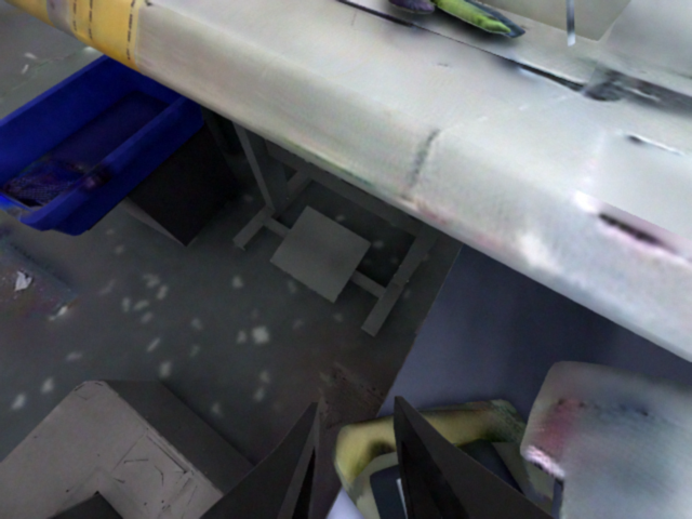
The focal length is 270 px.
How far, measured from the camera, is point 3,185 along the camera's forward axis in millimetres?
679

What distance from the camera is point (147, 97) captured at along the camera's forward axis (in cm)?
82.4

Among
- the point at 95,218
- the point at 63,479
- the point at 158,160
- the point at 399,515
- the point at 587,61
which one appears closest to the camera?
the point at 587,61

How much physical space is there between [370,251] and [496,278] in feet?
1.954

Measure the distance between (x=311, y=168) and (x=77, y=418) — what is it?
2.473ft

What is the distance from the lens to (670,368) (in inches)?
14.05

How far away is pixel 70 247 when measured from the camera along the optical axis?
3.135 ft

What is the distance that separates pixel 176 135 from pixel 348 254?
1.922ft

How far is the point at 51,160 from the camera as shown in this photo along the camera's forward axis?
715 mm

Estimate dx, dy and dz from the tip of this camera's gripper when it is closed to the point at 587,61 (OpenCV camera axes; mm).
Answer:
(166, -201, 83)

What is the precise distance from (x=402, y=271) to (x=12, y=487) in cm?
92.7

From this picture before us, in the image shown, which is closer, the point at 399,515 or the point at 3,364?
the point at 399,515

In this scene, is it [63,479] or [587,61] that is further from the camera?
[63,479]

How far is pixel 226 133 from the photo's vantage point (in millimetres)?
1054

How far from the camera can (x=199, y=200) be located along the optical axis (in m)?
0.922

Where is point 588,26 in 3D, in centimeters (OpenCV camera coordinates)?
(17.6, -16.9, 19.4)

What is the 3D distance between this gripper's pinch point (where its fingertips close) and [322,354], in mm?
766

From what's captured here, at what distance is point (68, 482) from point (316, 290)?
643 millimetres

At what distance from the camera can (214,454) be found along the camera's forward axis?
0.600 m

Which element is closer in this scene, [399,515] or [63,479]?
[399,515]

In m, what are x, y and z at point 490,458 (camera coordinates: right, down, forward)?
(0.156, 0.215, 0.288)

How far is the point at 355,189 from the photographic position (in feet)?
2.266

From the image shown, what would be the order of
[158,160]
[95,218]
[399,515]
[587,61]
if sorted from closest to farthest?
[587,61], [399,515], [95,218], [158,160]

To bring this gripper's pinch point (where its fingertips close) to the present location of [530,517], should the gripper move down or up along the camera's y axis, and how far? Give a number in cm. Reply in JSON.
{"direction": "up", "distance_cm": 1.7}

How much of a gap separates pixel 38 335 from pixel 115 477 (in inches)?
25.10

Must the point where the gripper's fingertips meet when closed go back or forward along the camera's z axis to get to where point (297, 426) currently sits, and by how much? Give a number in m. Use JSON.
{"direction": "back", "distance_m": 0.022}

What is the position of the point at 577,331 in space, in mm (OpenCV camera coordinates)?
(324, 101, 374)
